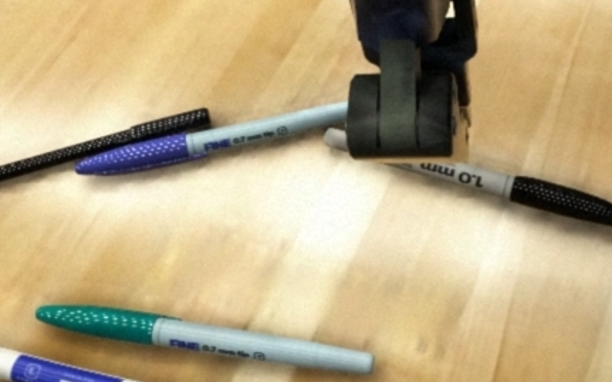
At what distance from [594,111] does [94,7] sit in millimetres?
269

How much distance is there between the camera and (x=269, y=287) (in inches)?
13.96

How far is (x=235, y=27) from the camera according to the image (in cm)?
42.7

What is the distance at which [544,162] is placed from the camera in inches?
14.25

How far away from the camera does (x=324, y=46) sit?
1.352ft

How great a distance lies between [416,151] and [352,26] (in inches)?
8.86

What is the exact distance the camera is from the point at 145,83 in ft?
1.369

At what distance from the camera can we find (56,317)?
35.1 centimetres

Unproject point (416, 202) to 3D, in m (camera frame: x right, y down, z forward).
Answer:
(0.049, 0.005, 0.363)

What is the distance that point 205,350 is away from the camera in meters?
0.338

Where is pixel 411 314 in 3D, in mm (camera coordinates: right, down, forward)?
(43, 50, 339)

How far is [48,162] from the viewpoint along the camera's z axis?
39.3 centimetres
